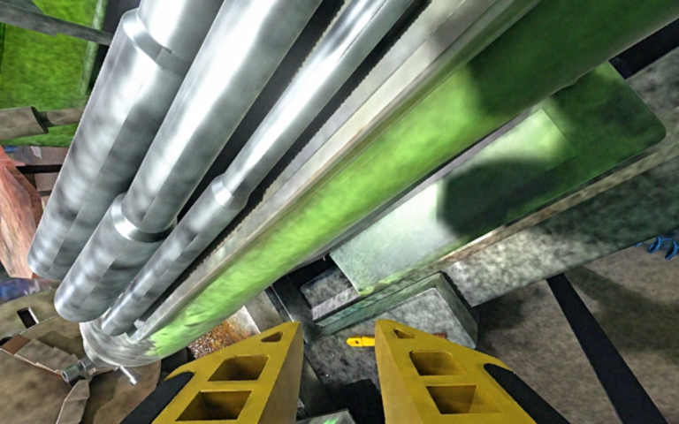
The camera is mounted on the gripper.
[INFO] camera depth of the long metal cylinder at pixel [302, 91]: 2.4 inches
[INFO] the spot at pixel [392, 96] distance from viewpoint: 2.3 inches
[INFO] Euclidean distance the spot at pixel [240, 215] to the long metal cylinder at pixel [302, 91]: 2.1 inches
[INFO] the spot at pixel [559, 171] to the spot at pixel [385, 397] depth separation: 5.2 inches
